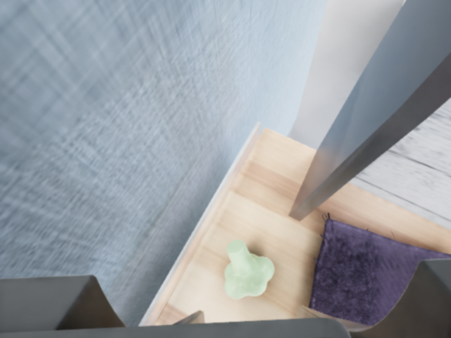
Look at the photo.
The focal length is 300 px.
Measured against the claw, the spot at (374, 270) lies right.
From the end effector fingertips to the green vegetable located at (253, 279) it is 1.3 inches.
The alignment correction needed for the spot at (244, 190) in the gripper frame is 0.0 inches left and 0.8 inches up.
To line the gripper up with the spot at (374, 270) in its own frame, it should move 3.3 inches right and 0.5 inches down.
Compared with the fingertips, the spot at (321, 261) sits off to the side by 2.0 inches right.
